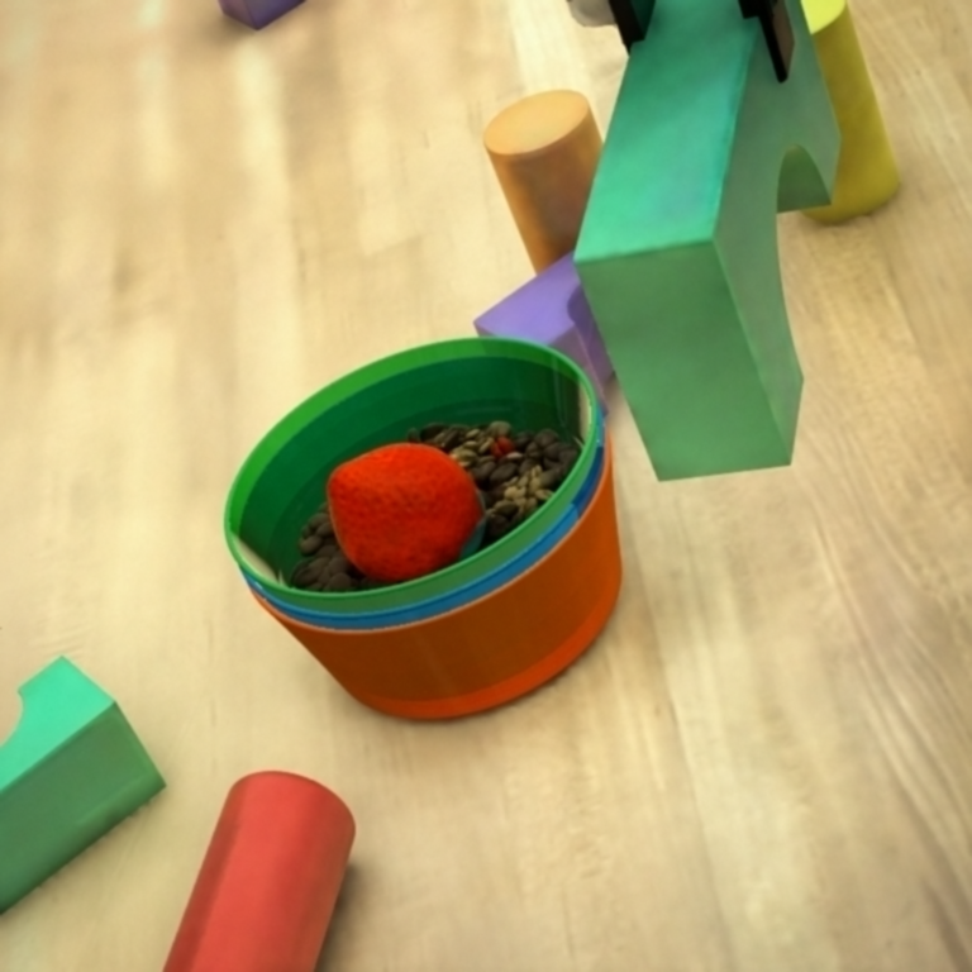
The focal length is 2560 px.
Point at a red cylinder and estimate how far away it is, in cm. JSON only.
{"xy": [272, 878], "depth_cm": 69.5}
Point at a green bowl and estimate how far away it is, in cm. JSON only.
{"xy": [424, 394], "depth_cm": 82.2}
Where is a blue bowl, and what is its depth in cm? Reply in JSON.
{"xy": [460, 599], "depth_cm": 72.8}
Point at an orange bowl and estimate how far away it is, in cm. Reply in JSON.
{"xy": [411, 657], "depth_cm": 74.4}
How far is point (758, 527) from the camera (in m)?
0.794
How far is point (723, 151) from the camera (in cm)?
65.1
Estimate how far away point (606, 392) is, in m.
0.876
